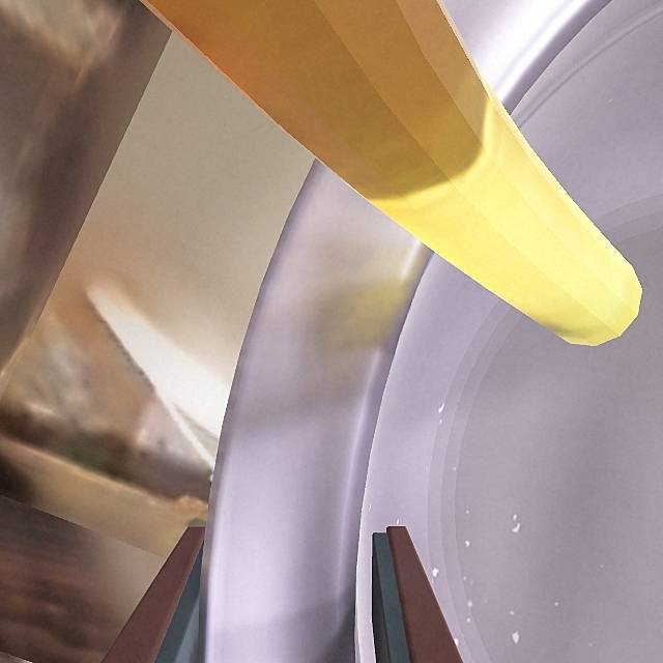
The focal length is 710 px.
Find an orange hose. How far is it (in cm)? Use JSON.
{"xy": [392, 106], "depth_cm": 5.9}
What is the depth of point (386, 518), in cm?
24.2
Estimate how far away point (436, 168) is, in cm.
7.1
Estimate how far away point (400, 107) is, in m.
0.06
